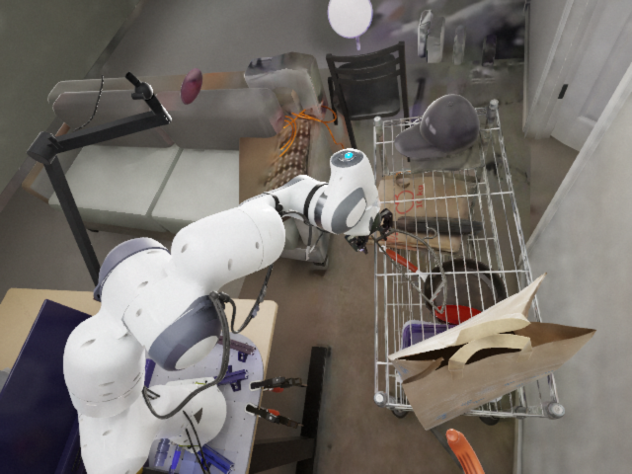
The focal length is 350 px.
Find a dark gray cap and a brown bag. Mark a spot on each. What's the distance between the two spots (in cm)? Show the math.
Dark gray cap: at (444, 133), depth ≈ 103.2 cm
Brown bag: at (479, 364), depth ≈ 56.4 cm
Offset across the image ≈ 51.7 cm
Depth offset = 103.2 - 56.4 = 46.8 cm
Total distance = √(offset across the image² + depth offset²) = √(51.7² + 46.8²) = 69.7 cm
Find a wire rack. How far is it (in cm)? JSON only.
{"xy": [494, 105], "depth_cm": 113.3}
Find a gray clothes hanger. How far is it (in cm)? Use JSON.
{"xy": [443, 281], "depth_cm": 93.1}
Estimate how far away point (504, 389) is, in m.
0.744
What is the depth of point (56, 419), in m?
0.927
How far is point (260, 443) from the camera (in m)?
1.126
